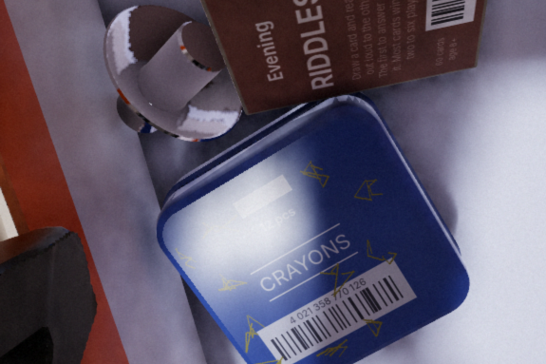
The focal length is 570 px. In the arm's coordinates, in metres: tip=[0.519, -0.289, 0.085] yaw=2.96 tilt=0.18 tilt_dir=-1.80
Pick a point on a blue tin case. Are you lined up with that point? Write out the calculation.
Blue tin case: pixel (291, 114)
Spot straight below the gripper: (327, 149)
Offset right in the image ≈ -0.009 m
Offset up in the image ≈ 0.004 m
Image right, in the arm's axes = (cos(yaw), sin(yaw)) = (cos(2.96), sin(2.96)) = (-0.984, 0.181)
Image up, in the arm's axes = (-sin(yaw), cos(yaw)) = (-0.181, -0.984)
Move = offset right × image right + offset up × image up = -0.009 × (-0.984, 0.181) + 0.004 × (-0.181, -0.984) = (0.008, -0.006) m
Target = tip + move = (0.519, -0.289) + (0.008, -0.006) = (0.527, -0.295) m
Length of the move = √(0.008² + (-0.006)²) = 0.010 m
Lined up (within 0.02 m)? 0.010 < 0.02, so yes
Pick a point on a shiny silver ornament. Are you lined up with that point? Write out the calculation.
Shiny silver ornament: pixel (170, 51)
Spot straight below the gripper: (327, 149)
Offset right in the image ≈ -0.036 m
Offset up in the image ≈ 0.022 m
Image right, in the arm's axes = (cos(yaw), sin(yaw)) = (cos(2.96), sin(2.96)) = (-0.984, 0.181)
Image up, in the arm's axes = (-sin(yaw), cos(yaw)) = (-0.181, -0.984)
Move = offset right × image right + offset up × image up = -0.036 × (-0.984, 0.181) + 0.022 × (-0.181, -0.984) = (0.031, -0.028) m
Target = tip + move = (0.519, -0.289) + (0.031, -0.028) = (0.550, -0.317) m
Length of the move = √(0.031² + (-0.028)²) = 0.042 m
Lined up (within 0.02 m)? 0.042 ≥ 0.02, so no
